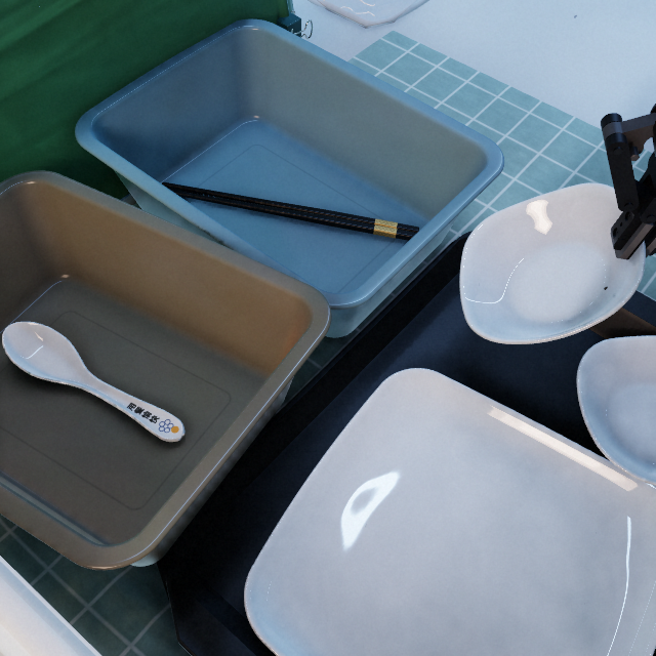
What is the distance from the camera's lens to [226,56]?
0.735 metres

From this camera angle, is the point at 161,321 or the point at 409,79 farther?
the point at 409,79

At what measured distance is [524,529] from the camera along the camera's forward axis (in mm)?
536

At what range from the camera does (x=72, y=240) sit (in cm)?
63.5

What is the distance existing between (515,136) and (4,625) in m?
0.642

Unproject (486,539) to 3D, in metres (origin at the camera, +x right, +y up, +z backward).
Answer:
(0.108, -0.144, -0.531)

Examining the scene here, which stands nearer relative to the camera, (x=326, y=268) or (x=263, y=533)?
(x=263, y=533)

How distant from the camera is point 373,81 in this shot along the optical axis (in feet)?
2.265

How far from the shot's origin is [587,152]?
30.84 inches

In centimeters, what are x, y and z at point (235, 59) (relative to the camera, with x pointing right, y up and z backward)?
(-8.8, 25.5, -74.5)

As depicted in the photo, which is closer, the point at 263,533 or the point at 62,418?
the point at 263,533

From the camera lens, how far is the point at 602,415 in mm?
592

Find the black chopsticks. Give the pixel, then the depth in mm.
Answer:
[334, 214], 706 mm

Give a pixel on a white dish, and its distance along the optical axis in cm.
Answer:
(506, 279), 57.8 cm

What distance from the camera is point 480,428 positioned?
0.578 meters

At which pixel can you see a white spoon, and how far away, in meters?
[39, 362], 0.601 meters

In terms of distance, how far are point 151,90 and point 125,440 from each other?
31.5 cm

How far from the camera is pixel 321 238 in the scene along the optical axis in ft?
2.293

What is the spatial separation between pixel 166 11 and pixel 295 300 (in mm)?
308

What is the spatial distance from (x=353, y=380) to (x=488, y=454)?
11.8cm
